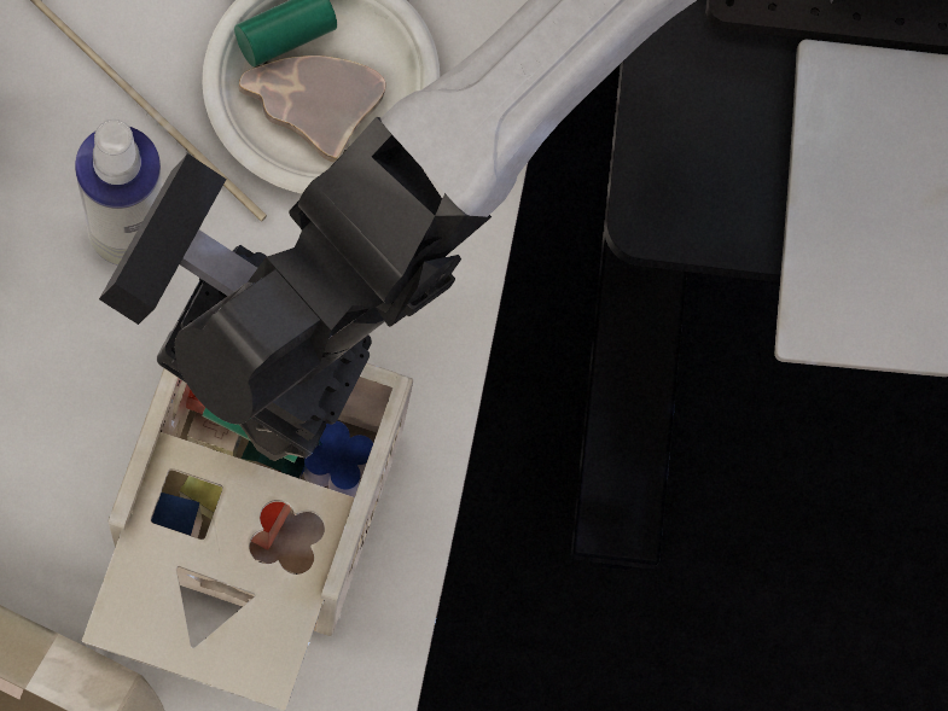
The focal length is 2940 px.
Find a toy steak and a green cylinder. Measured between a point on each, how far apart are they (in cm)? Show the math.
Toy steak: pixel (327, 111), depth ≈ 187.9 cm
Green cylinder: pixel (317, 22), depth ≈ 187.6 cm
Offset in the image plane ≈ 5.7 cm
Depth offset = 187.9 − 187.6 = 0.3 cm
Straight-line distance = √(offset in the image plane² + depth offset²) = √(5.7² + 0.3²) = 5.7 cm
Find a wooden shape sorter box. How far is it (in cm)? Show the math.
Pixel: (331, 524)
Edge pixels: (126, 468), (362, 549)
Size in pixels = √((362 − 126)² + (549 − 468)²) = 250 px
Real size ≈ 14.4 cm
Distance = focal length × real size ÷ size in pixels = 2940 × 14.4 ÷ 250 = 169.3 cm
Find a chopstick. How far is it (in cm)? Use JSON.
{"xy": [67, 29], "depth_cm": 189.5}
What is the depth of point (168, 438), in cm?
171.3
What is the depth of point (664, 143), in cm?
174.1
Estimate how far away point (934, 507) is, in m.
2.617
